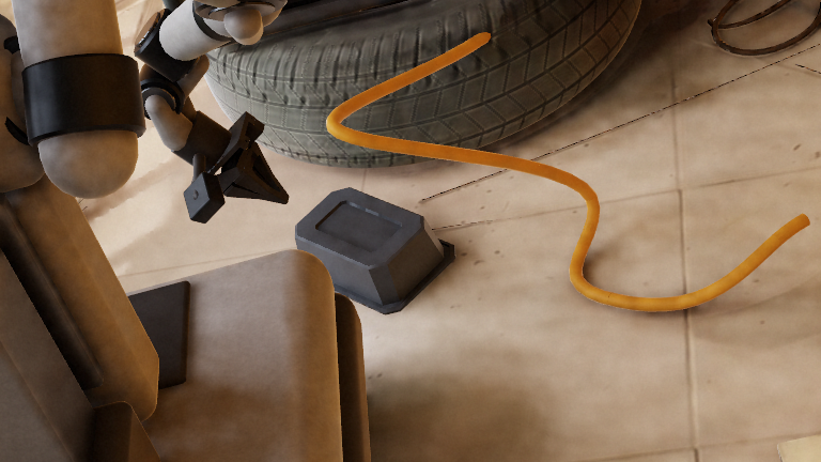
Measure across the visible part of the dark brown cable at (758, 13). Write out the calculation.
Actual span: about 8.8 cm
Edges: (722, 28), (787, 2)
Span in the image = sqrt((787 - 722)^2 + (28 - 2)^2) = 70 px
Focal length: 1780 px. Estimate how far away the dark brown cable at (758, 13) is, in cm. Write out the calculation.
Distance = focal length * actual span / span in the image = 1780 * 8.8 / 70 = 223.8 cm
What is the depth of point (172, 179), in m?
2.353
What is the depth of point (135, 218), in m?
2.309
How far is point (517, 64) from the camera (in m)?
2.122
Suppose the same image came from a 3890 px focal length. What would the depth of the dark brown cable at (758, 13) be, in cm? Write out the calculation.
Distance = focal length * actual span / span in the image = 3890 * 8.8 / 70 = 489.0 cm
